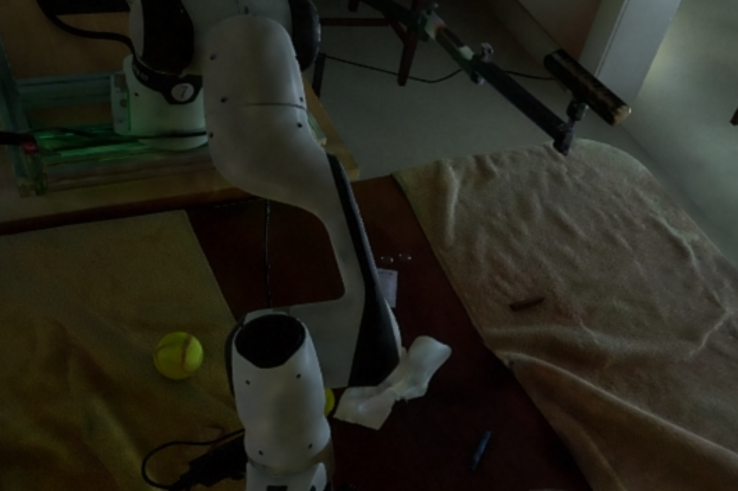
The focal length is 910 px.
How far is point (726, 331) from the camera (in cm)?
159.8
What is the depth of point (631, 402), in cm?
143.3
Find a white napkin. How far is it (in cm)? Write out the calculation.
Position in the image: (375, 401)
Edge pixels: (346, 421), (446, 345)
Size in the image = sqrt((446 - 346)^2 + (421 - 345)^2) = 126 px
Actual size: about 18.4 cm
Distance = focal length * actual size / size in the image = 910 * 18.4 / 126 = 132.9 cm
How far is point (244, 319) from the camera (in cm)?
97.7
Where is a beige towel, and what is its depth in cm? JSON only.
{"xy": [691, 412], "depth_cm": 145.2}
